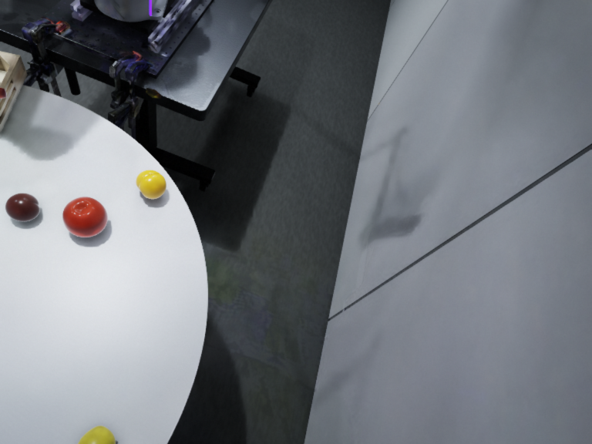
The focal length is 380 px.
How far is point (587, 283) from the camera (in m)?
0.541
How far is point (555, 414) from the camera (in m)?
0.517
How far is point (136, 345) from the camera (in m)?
0.680
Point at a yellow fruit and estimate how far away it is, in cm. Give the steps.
Position in the image: (146, 183)
Endpoints: (140, 173), (162, 194)
Size in pixels = sqrt((162 - 140)^2 + (194 - 173)^2) = 30 px
Actual size ≈ 6.1 cm
Distance from the camera = focal length * actual size / size in pixels = 380 * 6.1 / 30 = 77.3 cm
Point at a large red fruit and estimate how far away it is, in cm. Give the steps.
Position in the image: (89, 217)
Endpoints: (69, 202), (100, 232)
Size in pixels = sqrt((100 - 69)^2 + (232 - 202)^2) = 43 px
Actual size ≈ 7.6 cm
Distance from the camera = focal length * actual size / size in pixels = 380 * 7.6 / 43 = 67.2 cm
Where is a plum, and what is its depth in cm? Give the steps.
Position in the image: (20, 204)
Endpoints: (22, 193), (22, 221)
Size in pixels = 221 - 193 = 28 px
Actual size ≈ 5.0 cm
Distance from the camera = focal length * actual size / size in pixels = 380 * 5.0 / 28 = 67.9 cm
